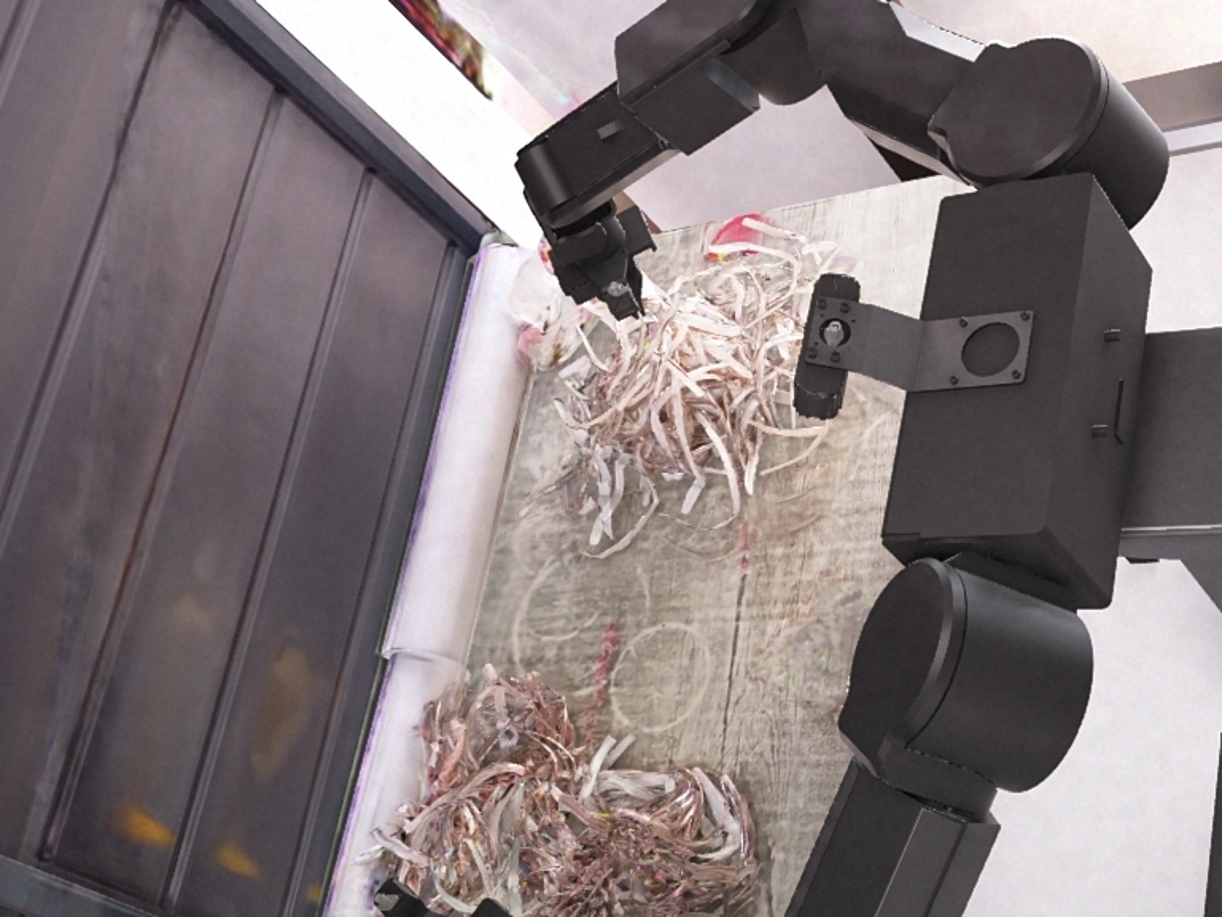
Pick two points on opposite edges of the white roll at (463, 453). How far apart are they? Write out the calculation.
Physical size ~ 9.5 cm
Endpoints: (431, 446), (513, 466)
Apparent size = sqrt((513 - 431)**2 + (466 - 446)**2) = 84 px
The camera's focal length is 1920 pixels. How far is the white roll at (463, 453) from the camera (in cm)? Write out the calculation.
Distance from the camera = focal length * physical size / apparent size = 1920 * 9.5 / 84 = 217.1 cm
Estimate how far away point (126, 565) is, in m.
1.80
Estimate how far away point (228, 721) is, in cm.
188.6
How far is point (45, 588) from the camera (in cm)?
171.7
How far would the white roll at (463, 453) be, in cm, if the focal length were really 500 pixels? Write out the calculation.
Distance from the camera = focal length * physical size / apparent size = 500 * 9.5 / 84 = 56.5 cm
